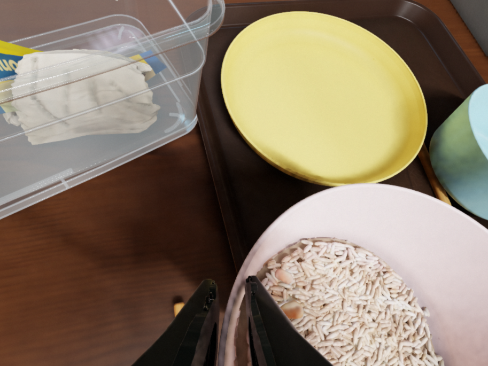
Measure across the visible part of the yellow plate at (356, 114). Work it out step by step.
Actual span ≈ 18.8 cm
Edges: (226, 51), (420, 148)
Apparent span = √((420 - 226)² + (148 - 51)²) = 217 px
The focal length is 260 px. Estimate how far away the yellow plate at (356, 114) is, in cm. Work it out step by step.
Distance from the camera = focal length · actual span / apparent span = 260 · 18.8 / 217 = 22.5 cm
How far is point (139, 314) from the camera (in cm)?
17.4
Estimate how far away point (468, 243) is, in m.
0.10
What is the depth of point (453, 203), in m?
0.23
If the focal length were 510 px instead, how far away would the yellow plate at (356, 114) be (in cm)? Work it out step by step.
Distance from the camera = focal length · actual span / apparent span = 510 · 18.8 / 217 = 44.2 cm
